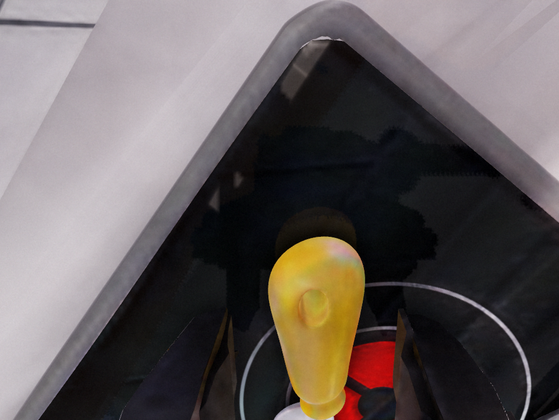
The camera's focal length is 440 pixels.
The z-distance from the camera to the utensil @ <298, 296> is 10.2 centimetres.
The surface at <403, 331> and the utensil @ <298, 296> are 2.8 centimetres apart.
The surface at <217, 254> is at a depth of 12.3 centimetres.
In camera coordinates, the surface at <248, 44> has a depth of 10.6 centimetres.
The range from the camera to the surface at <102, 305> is 13.2 centimetres.
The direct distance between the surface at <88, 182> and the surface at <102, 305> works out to 3.6 centimetres.
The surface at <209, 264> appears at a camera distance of 12.5 centimetres.
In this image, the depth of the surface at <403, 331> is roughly 10.7 centimetres.
